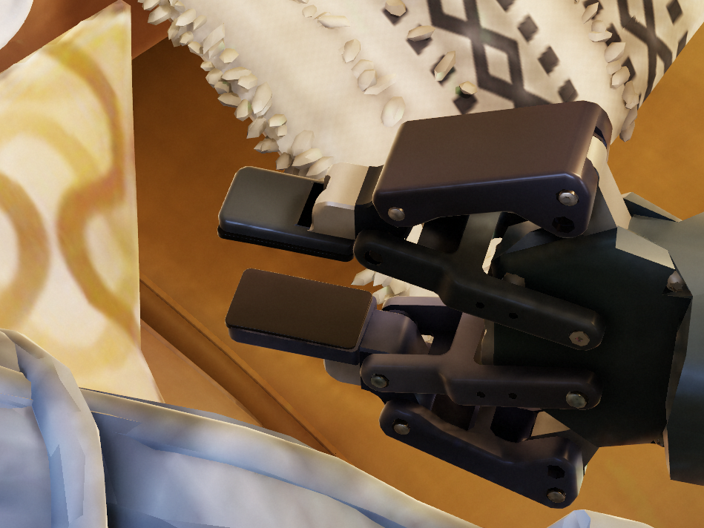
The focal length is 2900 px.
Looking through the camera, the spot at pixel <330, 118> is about 1.91 meters away.
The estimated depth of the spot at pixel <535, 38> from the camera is 1.97 meters.
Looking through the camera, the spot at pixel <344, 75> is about 1.92 meters away.
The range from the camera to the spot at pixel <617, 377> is 0.77 meters.
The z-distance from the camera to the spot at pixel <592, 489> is 1.92 meters.
